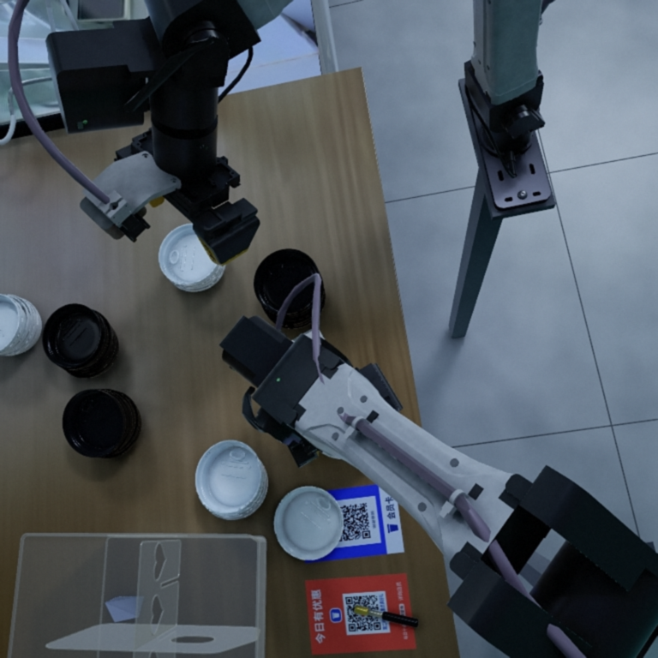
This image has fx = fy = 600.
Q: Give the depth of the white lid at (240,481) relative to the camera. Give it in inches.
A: about 27.7 inches
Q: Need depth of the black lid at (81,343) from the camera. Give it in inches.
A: about 30.6 inches
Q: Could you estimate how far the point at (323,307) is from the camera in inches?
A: about 30.1 inches
